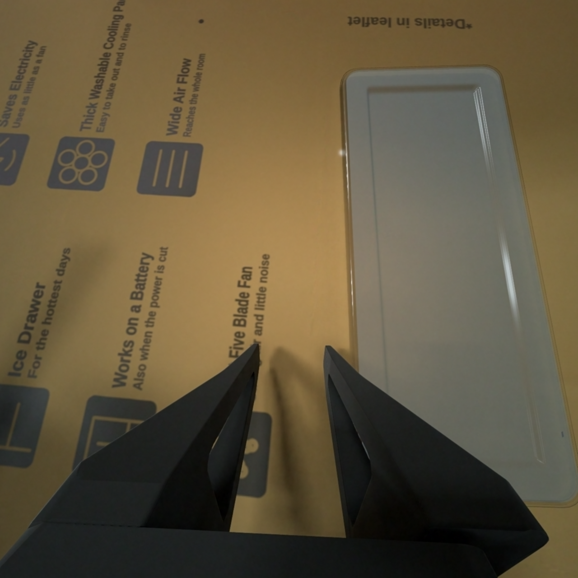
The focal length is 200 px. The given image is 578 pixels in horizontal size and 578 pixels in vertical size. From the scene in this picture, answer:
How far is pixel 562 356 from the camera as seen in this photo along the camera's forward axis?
12.0 cm

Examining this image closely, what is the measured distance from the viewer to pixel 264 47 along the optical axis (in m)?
0.163

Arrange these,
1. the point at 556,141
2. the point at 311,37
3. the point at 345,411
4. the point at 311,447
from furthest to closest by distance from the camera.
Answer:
the point at 311,37 → the point at 556,141 → the point at 311,447 → the point at 345,411

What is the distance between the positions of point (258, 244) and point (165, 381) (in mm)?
107

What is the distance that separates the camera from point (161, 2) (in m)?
0.174

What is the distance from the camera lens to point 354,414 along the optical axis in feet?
0.200

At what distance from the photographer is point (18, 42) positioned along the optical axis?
171 mm

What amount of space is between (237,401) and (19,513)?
6.15 inches

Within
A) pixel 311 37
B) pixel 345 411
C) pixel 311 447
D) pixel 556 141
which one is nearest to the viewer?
pixel 345 411

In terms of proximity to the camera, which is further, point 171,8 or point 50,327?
point 171,8

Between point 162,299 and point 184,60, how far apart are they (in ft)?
0.652

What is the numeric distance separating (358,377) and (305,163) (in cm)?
14.6

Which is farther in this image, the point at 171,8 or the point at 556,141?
the point at 171,8

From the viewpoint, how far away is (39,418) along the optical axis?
0.122 metres

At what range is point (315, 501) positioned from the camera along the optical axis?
0.111 m

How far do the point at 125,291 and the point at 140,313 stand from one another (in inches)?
0.74

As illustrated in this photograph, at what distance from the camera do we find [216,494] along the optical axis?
70mm

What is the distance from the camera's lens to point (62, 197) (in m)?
0.146

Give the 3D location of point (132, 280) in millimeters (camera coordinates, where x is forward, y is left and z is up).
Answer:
(135, 107, 6)

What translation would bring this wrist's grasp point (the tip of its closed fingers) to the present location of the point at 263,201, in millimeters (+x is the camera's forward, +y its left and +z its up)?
(31, 20, 99)

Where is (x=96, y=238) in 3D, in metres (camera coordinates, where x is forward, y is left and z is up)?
(0.140, 0.137, 0.036)

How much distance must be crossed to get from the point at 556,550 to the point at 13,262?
373 millimetres

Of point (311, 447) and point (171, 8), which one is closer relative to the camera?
point (311, 447)

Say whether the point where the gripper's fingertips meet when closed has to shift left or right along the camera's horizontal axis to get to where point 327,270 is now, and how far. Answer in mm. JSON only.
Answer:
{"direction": "right", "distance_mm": 24}

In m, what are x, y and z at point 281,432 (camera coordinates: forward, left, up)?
(0.117, 0.005, -0.086)

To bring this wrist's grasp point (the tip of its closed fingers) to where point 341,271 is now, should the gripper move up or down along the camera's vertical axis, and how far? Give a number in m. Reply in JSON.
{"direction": "up", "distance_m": 0.048}

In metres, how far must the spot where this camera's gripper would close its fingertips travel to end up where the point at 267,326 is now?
0.026
